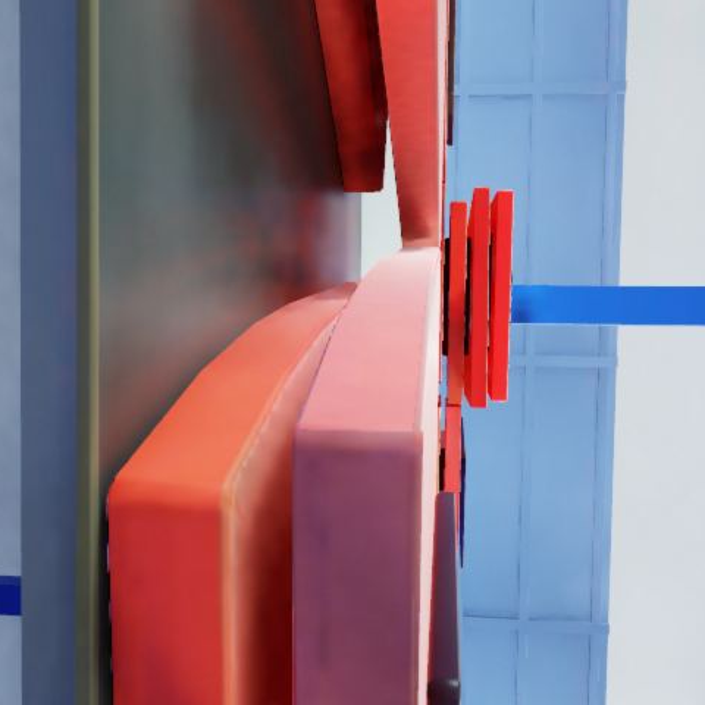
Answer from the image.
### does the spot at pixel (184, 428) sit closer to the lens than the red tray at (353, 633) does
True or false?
False

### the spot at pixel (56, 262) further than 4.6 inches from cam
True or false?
True

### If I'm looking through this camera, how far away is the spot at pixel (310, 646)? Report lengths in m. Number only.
0.127

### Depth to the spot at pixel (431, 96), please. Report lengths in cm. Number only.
31.0

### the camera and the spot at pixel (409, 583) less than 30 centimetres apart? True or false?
True

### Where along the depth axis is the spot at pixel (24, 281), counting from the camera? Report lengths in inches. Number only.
6.2

